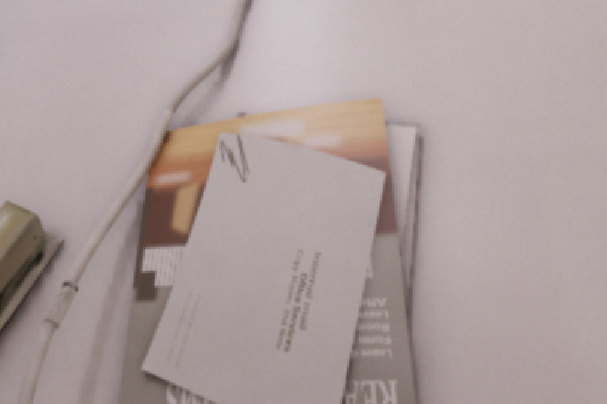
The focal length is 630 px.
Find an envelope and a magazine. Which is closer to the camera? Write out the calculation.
Envelope: pixel (224, 324), depth ≈ 46.3 cm
Magazine: pixel (185, 166), depth ≈ 55.8 cm
Comparison: 46.3 < 55.8
Closer to the camera: envelope
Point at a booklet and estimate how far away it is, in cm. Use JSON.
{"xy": [406, 272], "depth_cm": 47.6}
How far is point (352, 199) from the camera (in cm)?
49.9
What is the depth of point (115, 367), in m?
0.491
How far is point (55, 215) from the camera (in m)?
0.584
